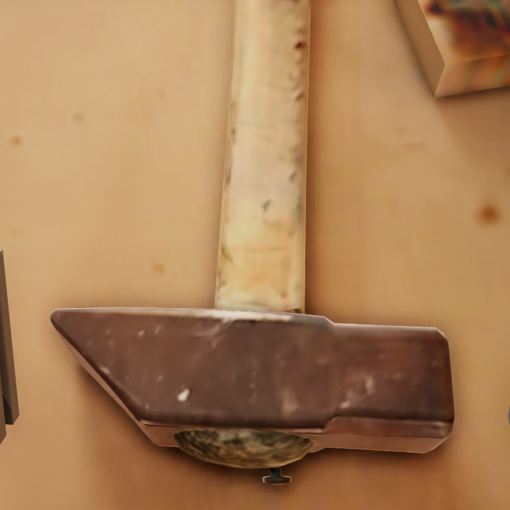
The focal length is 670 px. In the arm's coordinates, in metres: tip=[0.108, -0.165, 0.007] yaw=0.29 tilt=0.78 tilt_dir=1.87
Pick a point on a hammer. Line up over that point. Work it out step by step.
Hammer: at (248, 386)
Spot straight below the gripper: (260, 413)
Gap right in the picture: about -0.002 m
Gap up in the picture: about 0.004 m
Picture right, in the arm's axes = (cos(yaw), sin(yaw)) = (cos(0.29), sin(0.29)) = (0.958, 0.286)
Picture up, in the arm's axes = (-sin(yaw), cos(yaw)) = (-0.286, 0.958)
Move = gap right * picture right + gap up * picture up = -0.002 * (0.958, 0.286) + 0.004 * (-0.286, 0.958) = (-0.003, 0.003) m
Target = tip + move = (0.108, -0.165) + (-0.003, 0.003) = (0.105, -0.162) m
Distance to move = sqrt((-0.003)^2 + 0.003^2) = 0.004 m
Already lined up (within 0.02 m)? 0.004 < 0.02, so yes
